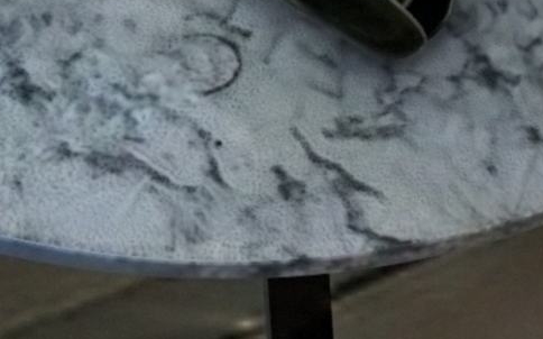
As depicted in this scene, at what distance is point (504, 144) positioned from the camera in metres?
2.051

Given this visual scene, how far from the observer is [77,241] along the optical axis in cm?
199.4

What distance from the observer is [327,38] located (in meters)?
2.094

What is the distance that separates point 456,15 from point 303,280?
1.745 ft

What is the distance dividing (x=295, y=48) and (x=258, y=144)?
0.263 ft

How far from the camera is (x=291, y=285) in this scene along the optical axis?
259.8 centimetres

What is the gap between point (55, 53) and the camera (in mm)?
2078

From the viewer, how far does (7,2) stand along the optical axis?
2100mm

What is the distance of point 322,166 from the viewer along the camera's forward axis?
2.035m

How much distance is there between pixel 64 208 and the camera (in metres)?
2.008

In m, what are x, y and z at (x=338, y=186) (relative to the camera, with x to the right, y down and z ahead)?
(0.042, 0.011, 2.027)

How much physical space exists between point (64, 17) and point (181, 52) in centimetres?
8.0

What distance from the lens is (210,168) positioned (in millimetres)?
2030

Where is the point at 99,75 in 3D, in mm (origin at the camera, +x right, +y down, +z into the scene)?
(-110, -60, 2069)

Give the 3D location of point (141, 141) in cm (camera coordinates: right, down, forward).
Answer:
(-8.2, -1.7, 204.0)

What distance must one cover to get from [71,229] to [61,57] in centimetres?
13.3

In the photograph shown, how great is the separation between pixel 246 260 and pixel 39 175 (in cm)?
14.3
